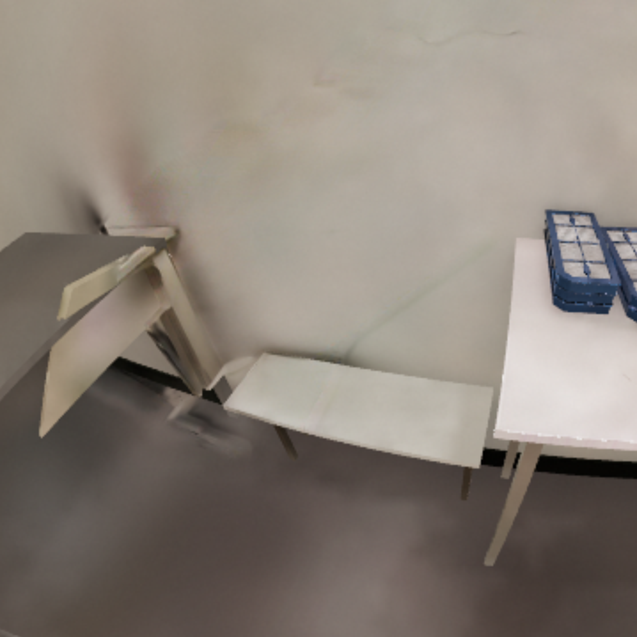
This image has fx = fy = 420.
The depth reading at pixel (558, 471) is 40.6 in.
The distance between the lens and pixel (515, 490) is 24.1 in.
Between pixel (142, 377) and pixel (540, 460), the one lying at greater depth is pixel (142, 377).
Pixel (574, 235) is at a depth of 20.8 in.
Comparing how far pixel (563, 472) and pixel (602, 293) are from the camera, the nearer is pixel (602, 293).
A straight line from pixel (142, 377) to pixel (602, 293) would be 69.9 in long.
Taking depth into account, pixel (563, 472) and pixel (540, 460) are 4.1 in apart.
